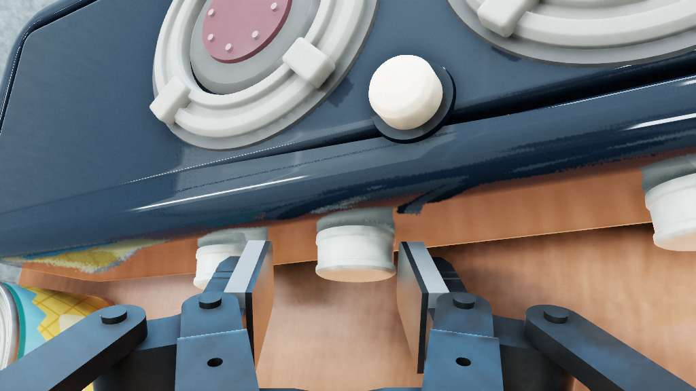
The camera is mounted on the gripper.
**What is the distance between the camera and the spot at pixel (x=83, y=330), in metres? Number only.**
0.100

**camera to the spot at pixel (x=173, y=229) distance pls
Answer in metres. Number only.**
0.169

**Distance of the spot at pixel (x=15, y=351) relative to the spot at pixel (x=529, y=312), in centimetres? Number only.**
18.6

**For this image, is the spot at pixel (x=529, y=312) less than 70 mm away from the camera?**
no

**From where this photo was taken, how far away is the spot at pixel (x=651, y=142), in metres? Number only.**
0.108

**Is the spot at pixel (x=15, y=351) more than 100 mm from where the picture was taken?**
yes

